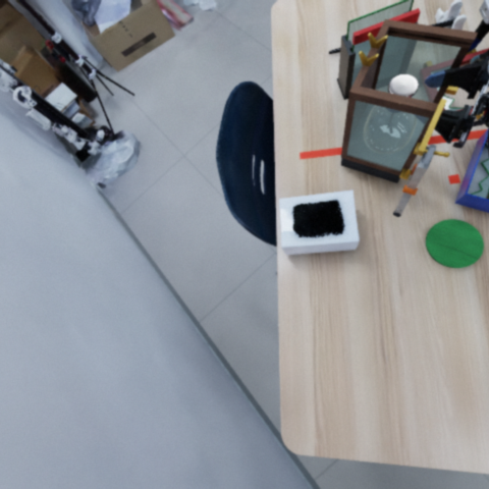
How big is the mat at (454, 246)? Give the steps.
Real span ≈ 10.4 cm
Edges: (454, 219), (454, 267)
Span in the image = 267 - 219 = 48 px
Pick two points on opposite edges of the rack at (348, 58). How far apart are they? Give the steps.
Real span ≈ 13.5 cm
Edges: (343, 98), (348, 40)
Span in the image = √((348 - 343)² + (98 - 40)²) = 58 px
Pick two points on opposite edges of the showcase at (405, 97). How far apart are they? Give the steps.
Real span ≈ 14.2 cm
Edges: (355, 80), (442, 110)
Span in the image = √((442 - 355)² + (110 - 80)²) = 92 px
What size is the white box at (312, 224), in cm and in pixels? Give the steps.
Real span ≈ 15.3 cm
Edges: (281, 228), (356, 219)
Span in the image = √((356 - 281)² + (228 - 219)²) = 76 px
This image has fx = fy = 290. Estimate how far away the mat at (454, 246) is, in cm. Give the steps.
Depth = focal length · real span / span in the image = 290 · 10.4 / 48 = 62.8 cm
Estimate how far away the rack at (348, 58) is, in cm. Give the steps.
Depth = focal length · real span / span in the image = 290 · 13.5 / 58 = 67.5 cm
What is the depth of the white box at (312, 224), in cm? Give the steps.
Depth = focal length · real span / span in the image = 290 · 15.3 / 76 = 58.4 cm
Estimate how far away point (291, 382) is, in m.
0.625
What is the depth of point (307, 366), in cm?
62.5
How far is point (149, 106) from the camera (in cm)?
187.1
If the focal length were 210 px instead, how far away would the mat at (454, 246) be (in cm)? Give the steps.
Depth = focal length · real span / span in the image = 210 · 10.4 / 48 = 45.5 cm
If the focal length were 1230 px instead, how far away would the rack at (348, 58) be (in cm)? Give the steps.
Depth = focal length · real span / span in the image = 1230 · 13.5 / 58 = 286.3 cm
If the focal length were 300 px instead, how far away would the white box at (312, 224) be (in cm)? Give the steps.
Depth = focal length · real span / span in the image = 300 · 15.3 / 76 = 60.4 cm
